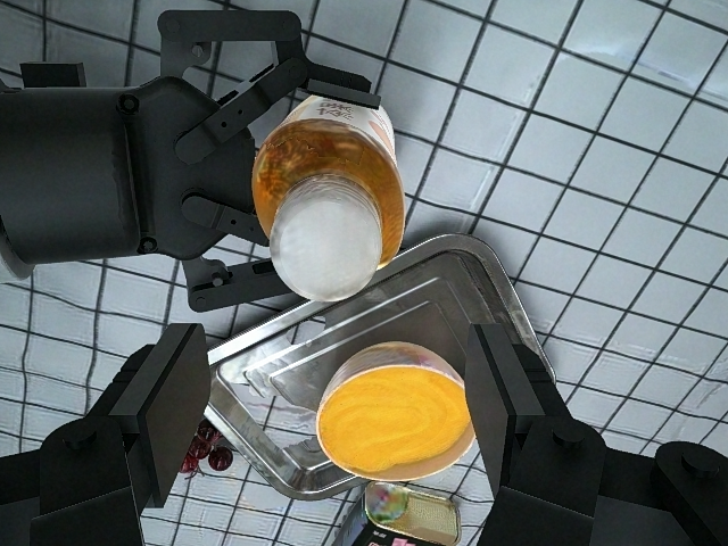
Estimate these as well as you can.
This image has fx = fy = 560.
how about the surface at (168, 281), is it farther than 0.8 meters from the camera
no

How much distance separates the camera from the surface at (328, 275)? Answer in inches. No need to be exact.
approx. 7 inches

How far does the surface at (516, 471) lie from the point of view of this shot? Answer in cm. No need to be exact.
approx. 9 centimeters

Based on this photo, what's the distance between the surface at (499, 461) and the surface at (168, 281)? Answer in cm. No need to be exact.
approx. 34 centimeters

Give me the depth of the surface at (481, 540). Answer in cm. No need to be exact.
approx. 7 centimeters

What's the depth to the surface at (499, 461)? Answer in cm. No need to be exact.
approx. 11 centimeters

